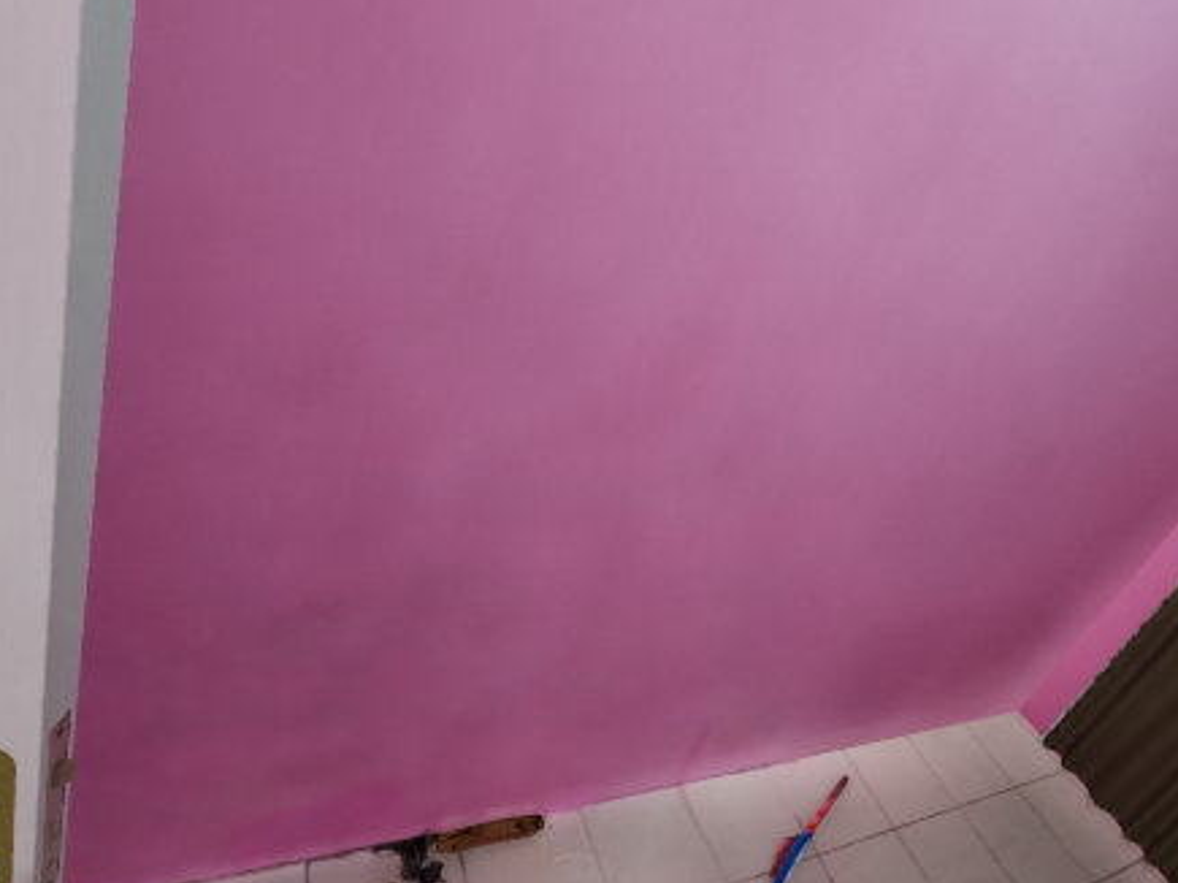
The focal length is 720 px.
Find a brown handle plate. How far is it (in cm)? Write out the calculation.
Position in the image: (483, 835)
Edges: (436, 844), (543, 821)
Apparent size = sqrt((543 - 436)**2 + (844 - 821)**2) = 109 px
True size ~ 25.1 cm
Distance = focal length * true size / apparent size = 720 * 25.1 / 109 = 165.8 cm
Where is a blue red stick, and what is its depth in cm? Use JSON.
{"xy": [786, 851], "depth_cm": 184.8}
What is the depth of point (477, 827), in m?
1.60
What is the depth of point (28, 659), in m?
0.51
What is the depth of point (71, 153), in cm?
36.5
